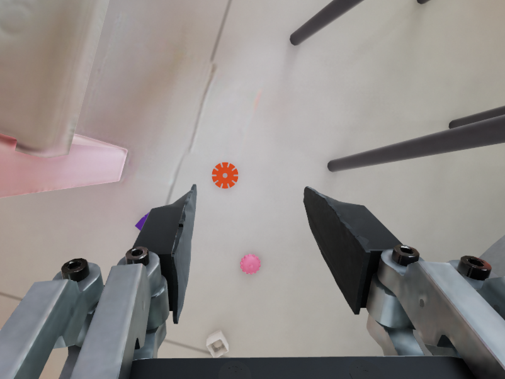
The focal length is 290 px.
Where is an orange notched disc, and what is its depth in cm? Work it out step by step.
Location: (224, 181)
Endpoints: (224, 162), (224, 188)
Apparent span = 188 - 162 = 26 px
True span ≈ 3.3 cm
Depth = focal length * true span / apparent span = 290 * 3.3 / 26 = 36.8 cm
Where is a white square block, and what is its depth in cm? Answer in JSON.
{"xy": [214, 346], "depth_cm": 36.9}
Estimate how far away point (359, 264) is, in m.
0.075
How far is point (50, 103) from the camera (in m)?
0.182
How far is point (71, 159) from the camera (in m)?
0.242
